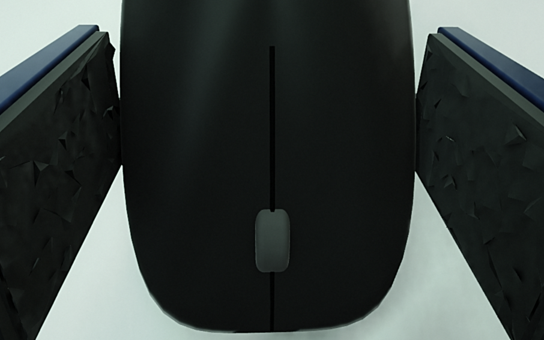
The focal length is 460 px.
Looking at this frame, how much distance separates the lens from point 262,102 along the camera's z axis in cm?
7.3

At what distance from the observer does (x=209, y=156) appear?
75mm

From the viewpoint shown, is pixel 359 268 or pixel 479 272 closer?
pixel 479 272

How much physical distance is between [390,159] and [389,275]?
0.022 meters

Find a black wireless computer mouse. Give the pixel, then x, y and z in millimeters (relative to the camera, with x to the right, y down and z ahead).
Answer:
(241,131), at (-5, -6, 74)

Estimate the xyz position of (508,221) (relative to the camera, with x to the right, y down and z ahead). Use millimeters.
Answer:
(29, 6, 57)

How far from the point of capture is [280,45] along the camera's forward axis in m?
0.071

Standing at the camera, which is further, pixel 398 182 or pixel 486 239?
pixel 398 182

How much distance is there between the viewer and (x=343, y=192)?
0.078m

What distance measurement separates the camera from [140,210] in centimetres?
8.2

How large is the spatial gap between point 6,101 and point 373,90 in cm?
5.3

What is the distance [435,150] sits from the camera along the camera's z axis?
0.262 feet

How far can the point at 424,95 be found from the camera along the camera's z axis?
86 millimetres

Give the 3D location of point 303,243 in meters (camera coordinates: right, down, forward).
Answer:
(0.006, 0.013, 0.082)

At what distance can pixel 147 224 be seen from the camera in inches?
3.22

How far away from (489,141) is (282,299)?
0.153 feet
